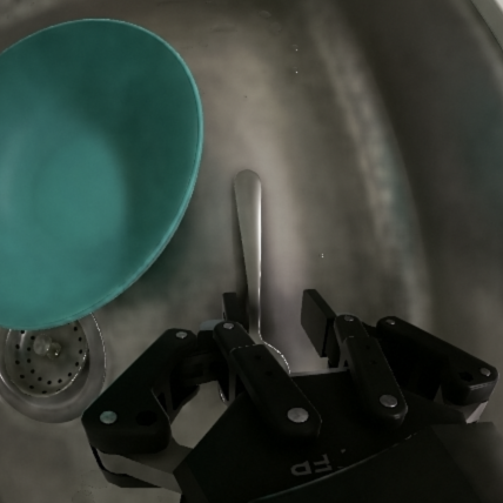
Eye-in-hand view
Reaching the teal bowl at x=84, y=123 means the fingers travel 4.7 in to the left, 4.4 in up and 2.3 in forward.
To grasp pixel x=384, y=253, the jaws have to slide right.
Getting the TCP in line with the silver spoon takes 0.2 in to the left and 2.0 in up.
In the gripper's forward direction, the gap from the tips to the silver spoon measures 1.6 in.
Before approaching pixel x=227, y=33, the arm must first move 0.7 in to the left and 7.6 in up.
